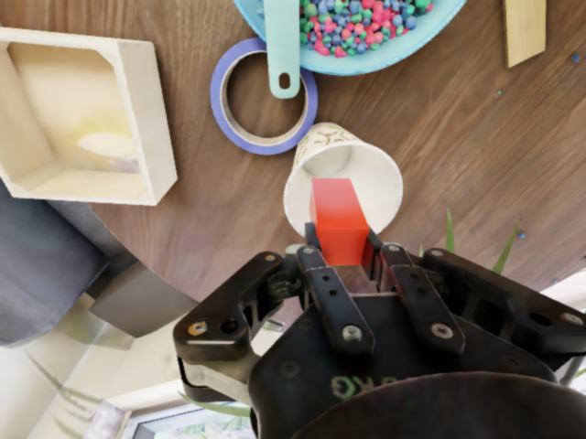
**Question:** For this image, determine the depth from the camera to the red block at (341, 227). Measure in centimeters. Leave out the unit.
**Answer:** 14.4

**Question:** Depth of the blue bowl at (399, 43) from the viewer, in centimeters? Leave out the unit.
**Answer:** 18.9

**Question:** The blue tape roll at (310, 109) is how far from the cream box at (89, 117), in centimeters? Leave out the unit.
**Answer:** 21.7

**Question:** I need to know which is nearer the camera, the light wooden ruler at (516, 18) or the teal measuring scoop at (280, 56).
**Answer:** teal measuring scoop

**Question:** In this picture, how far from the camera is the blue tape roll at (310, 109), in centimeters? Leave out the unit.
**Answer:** 24.1

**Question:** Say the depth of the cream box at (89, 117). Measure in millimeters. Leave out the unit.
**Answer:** 256

